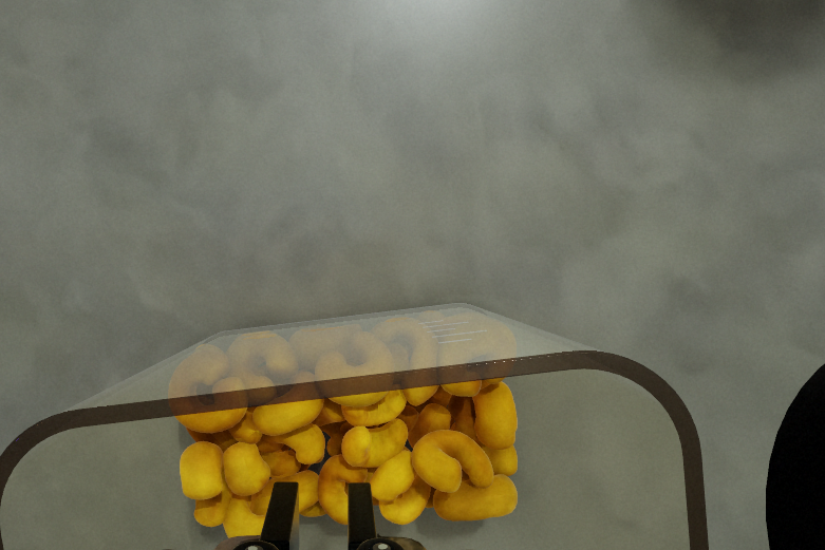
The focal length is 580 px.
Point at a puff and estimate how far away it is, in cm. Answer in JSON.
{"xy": [378, 444], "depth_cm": 24.5}
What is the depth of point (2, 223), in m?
0.274
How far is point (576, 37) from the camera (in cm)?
26.3
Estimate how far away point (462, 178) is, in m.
0.269
